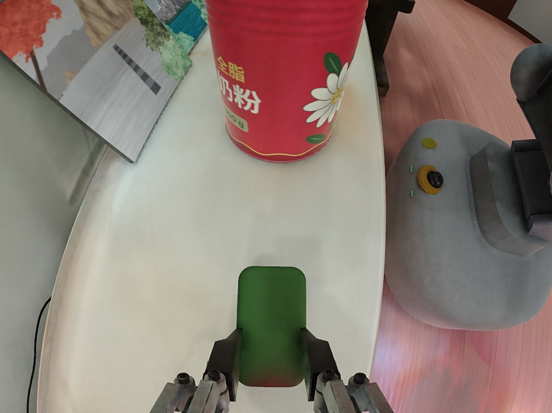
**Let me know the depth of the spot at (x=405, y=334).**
Roughly 60.0 cm.

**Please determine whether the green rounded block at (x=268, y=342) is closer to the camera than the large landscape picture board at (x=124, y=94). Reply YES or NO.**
YES.

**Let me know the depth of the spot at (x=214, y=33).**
About 16.3 cm.

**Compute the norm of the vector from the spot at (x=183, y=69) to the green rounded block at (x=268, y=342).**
Around 37.0 cm, point to point.

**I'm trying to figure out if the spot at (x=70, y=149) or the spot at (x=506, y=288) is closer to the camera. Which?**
The spot at (x=70, y=149) is in front.

